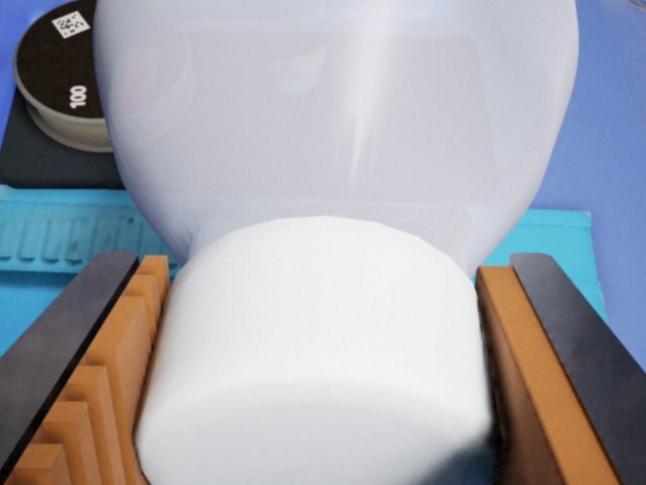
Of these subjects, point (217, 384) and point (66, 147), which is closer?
point (217, 384)

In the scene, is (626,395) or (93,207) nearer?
(626,395)

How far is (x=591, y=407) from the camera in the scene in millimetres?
43

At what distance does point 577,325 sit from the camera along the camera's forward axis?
2.07 inches

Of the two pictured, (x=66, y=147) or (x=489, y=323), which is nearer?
(x=489, y=323)

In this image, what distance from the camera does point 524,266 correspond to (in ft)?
0.203

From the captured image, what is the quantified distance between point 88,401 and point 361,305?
20 mm

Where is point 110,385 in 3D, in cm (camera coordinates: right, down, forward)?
(-1.6, 1.0, 5.1)

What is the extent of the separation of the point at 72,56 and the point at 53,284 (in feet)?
0.214

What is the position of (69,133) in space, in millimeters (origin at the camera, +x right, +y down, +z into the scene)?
(-72, -31, 198)

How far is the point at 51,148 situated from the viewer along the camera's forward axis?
0.199 m

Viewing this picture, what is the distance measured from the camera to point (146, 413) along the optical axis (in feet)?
0.167

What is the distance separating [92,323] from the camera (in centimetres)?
5.4

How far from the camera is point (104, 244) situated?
19.4 centimetres

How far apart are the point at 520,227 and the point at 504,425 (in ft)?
0.517

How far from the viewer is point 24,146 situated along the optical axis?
0.199 metres

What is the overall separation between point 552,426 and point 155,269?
0.120ft

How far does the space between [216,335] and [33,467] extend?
1.5 cm

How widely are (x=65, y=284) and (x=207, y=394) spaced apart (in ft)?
0.499

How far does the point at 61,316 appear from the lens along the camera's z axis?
5.5cm

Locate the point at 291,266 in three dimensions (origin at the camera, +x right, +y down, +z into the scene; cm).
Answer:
(-0.2, 0.2, 5.2)
